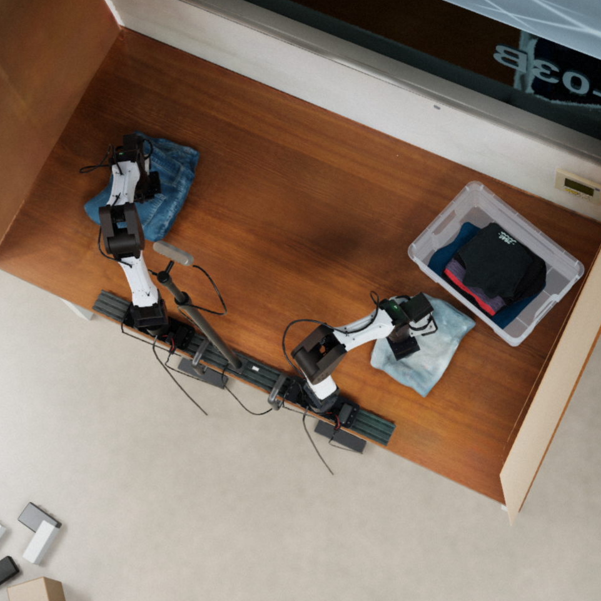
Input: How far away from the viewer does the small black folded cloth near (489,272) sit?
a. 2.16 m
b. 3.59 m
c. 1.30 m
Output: b
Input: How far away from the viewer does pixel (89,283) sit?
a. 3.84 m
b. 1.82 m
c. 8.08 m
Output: a
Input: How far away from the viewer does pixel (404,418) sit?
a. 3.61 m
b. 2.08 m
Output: a
